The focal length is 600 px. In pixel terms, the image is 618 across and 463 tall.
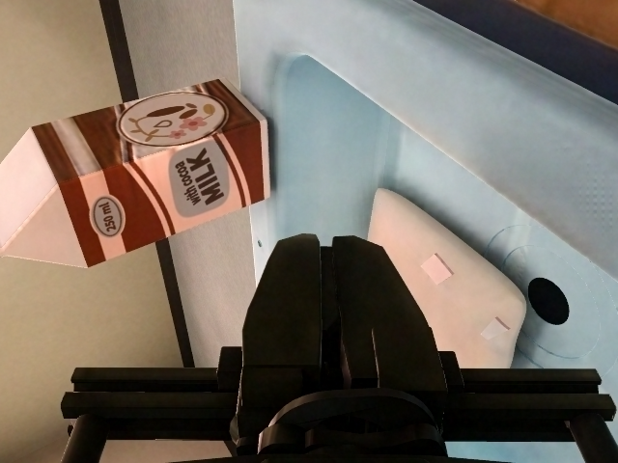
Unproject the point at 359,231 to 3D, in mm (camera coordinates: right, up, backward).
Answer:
(24, 0, -288)

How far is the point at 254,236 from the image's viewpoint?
29.1 cm

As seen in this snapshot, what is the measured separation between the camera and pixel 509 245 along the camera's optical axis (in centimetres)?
22.2

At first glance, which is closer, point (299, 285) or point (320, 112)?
point (299, 285)

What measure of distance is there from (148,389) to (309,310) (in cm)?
3.4

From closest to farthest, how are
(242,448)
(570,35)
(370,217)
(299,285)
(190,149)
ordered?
(242,448) → (299,285) → (570,35) → (190,149) → (370,217)

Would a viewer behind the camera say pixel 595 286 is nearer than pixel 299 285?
No

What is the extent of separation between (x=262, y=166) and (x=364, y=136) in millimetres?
47

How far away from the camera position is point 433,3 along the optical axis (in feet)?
0.649

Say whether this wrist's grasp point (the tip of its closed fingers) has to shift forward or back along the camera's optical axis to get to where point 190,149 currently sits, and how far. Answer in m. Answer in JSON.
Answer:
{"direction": "forward", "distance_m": 0.062}

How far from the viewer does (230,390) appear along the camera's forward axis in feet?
0.368

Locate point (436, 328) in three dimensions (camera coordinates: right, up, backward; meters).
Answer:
(0.054, -0.041, -0.254)

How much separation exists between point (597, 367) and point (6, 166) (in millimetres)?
220

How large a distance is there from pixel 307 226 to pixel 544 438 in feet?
0.560

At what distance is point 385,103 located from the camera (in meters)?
0.158

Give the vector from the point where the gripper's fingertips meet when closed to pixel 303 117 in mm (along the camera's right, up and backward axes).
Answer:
(-7, 53, -82)

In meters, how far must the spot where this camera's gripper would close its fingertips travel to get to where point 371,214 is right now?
0.138

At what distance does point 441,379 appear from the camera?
3.95 inches

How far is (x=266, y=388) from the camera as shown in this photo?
100 millimetres

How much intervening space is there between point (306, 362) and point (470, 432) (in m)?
0.035

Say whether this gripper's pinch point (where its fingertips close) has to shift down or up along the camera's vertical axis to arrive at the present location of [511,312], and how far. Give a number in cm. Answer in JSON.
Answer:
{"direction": "down", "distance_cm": 2.0}

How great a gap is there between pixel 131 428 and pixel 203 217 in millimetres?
131

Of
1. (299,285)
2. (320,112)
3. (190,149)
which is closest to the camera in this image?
(299,285)

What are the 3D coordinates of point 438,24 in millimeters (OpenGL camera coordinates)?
(31, 50, -143)

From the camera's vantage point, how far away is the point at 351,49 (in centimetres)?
16.2

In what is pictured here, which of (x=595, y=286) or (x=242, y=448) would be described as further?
(x=595, y=286)

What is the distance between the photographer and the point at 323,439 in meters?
0.095
